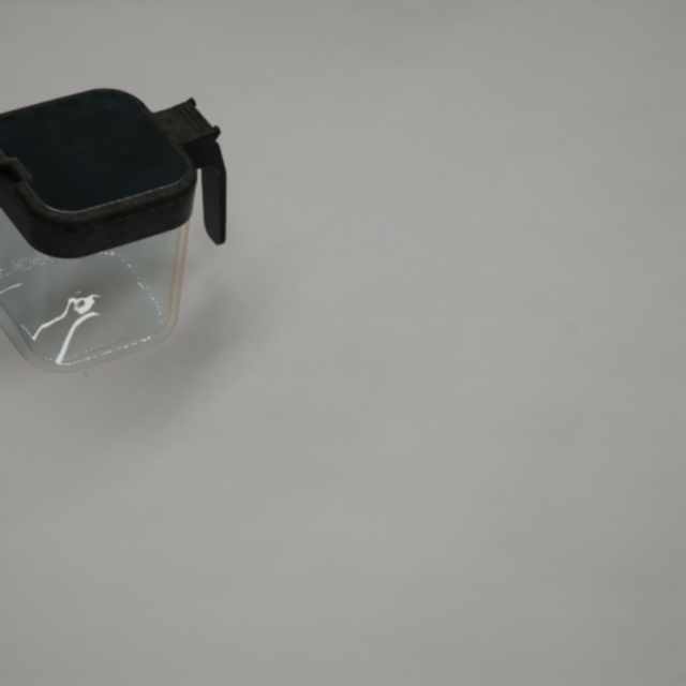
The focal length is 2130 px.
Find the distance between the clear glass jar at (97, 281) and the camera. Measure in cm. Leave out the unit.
86.7
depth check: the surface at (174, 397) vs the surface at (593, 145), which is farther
surface at (593, 145)
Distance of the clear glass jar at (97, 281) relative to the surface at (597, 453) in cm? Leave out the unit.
22.5
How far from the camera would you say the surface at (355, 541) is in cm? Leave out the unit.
85.5
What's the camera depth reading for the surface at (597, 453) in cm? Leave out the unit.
90.9
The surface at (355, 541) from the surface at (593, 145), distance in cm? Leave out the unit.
30.3
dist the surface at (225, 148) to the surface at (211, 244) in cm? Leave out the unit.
7.1
